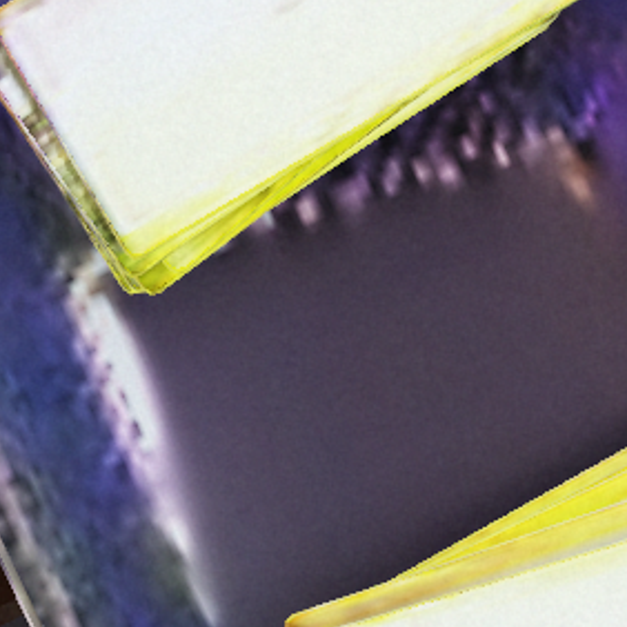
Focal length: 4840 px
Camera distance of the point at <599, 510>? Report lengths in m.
1.023
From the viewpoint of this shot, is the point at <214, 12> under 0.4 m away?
No.
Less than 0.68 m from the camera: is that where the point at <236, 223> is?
No.
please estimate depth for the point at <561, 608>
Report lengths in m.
0.995
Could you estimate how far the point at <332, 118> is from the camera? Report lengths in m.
1.002
